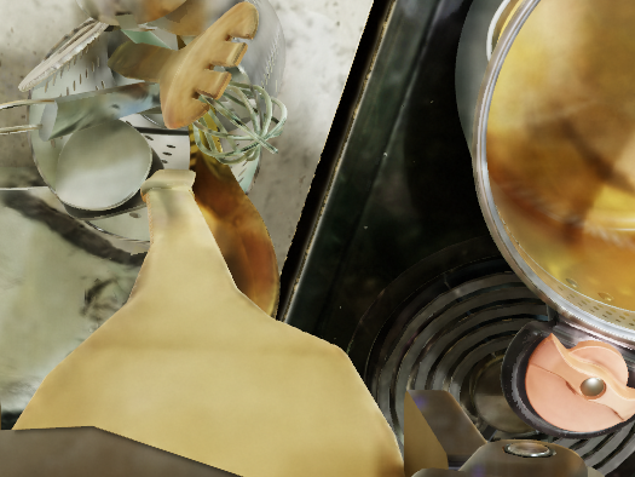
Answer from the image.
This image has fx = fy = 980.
When the slotted spatula at pixel (x=90, y=36) and the rounded utensil at pixel (x=111, y=148) are compared by camera distance, the farther is the rounded utensil.
Ranking the whisk at pixel (x=255, y=145) and pixel (x=468, y=443) by depth, the farther comes out as the whisk at pixel (x=255, y=145).
As the crow flies, the rounded utensil at pixel (x=111, y=148) to the slotted spatula at pixel (x=90, y=36) is 9.1 cm.
The direct distance between the whisk at pixel (x=255, y=145) and pixel (x=468, y=443) works out to 33.9 cm.
Of pixel (x=148, y=396) and pixel (x=531, y=386), the one in front from the camera's view is pixel (x=148, y=396).
The Euclidean distance from pixel (x=531, y=386) to pixel (x=146, y=317) measures 34.6 cm.
